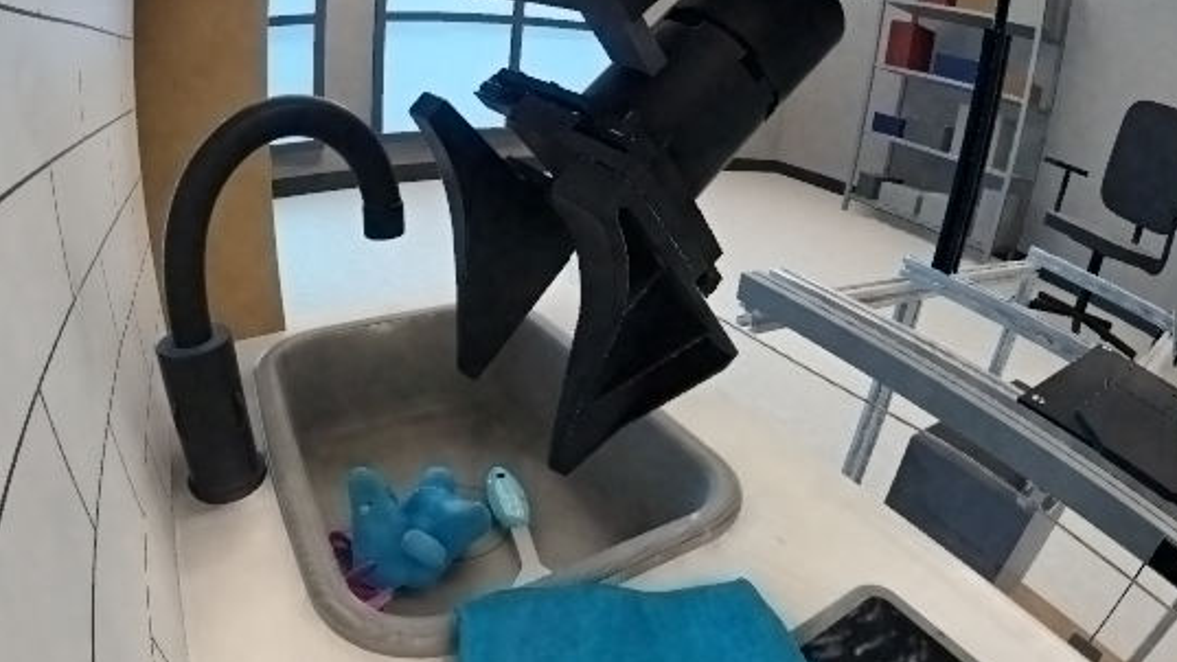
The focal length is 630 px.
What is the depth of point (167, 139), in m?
0.26
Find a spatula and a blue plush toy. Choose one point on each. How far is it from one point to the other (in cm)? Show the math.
Spatula: pixel (516, 511), depth ≈ 32.7 cm
Blue plush toy: pixel (439, 524), depth ≈ 27.9 cm
Difference in the image plane ≈ 2.8 cm
Depth difference = 32.7 - 27.9 = 4.8 cm
Total distance = sqrt(difference in the image plane^2 + depth difference^2) = sqrt(2.8^2 + 4.8^2) = 5.6 cm
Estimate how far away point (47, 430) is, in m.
0.09
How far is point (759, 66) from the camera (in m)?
0.19
